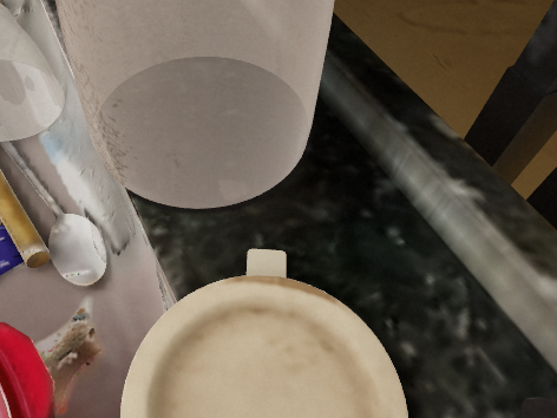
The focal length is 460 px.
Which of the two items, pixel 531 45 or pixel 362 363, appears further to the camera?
pixel 531 45

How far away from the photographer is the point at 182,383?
131 millimetres

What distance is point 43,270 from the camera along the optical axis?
278mm

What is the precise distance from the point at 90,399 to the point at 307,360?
16.0 cm

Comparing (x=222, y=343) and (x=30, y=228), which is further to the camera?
(x=30, y=228)

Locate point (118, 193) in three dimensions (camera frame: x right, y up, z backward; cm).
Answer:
(-9.2, 0.9, -25.4)

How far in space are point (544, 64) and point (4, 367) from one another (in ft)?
1.563

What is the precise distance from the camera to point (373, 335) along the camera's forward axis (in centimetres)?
13.9

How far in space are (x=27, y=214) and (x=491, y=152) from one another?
1.511 ft

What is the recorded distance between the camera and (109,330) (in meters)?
0.260

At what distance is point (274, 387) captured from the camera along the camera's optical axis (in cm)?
13.3

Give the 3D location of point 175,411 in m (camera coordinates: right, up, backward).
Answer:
(-0.029, -0.057, -0.126)

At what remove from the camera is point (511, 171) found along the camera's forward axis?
0.575m

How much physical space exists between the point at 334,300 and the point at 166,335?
2.05 inches

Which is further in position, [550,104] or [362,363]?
[550,104]

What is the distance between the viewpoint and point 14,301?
26.6 cm

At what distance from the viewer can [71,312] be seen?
0.265 m
